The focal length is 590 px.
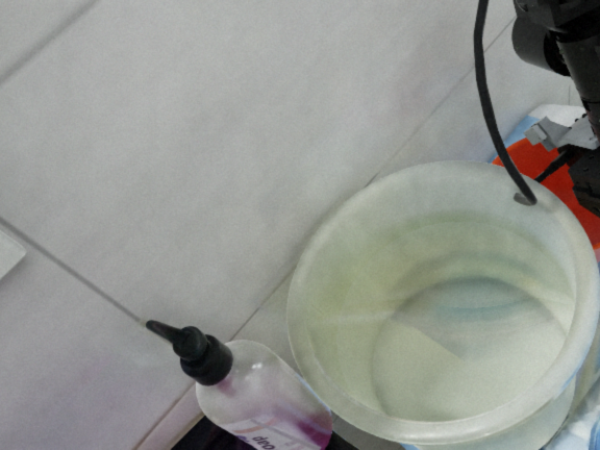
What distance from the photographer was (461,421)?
0.403m

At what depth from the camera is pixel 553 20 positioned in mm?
382

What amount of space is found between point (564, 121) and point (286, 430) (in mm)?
528

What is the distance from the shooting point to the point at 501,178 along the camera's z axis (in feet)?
1.607

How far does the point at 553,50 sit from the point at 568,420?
0.338m

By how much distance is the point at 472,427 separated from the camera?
1.302 feet

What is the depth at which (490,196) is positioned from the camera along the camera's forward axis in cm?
51.5

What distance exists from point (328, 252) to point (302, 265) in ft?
0.099

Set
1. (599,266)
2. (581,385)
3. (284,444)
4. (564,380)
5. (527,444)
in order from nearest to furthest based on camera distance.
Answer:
(564,380) < (284,444) < (527,444) < (581,385) < (599,266)

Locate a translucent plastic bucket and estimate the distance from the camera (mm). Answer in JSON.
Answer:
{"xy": [380, 332], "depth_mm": 530}

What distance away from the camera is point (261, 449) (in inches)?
18.25

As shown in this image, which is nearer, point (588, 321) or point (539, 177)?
point (588, 321)

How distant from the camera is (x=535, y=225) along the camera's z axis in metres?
0.494

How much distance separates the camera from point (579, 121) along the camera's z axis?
1.690ft

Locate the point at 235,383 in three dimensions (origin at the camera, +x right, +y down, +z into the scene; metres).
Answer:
(-0.043, 0.108, 0.403)

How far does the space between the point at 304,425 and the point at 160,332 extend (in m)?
0.149

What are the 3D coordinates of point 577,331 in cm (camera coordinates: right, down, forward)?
(19.4, 7.5, 40.1)

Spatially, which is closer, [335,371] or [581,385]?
[335,371]
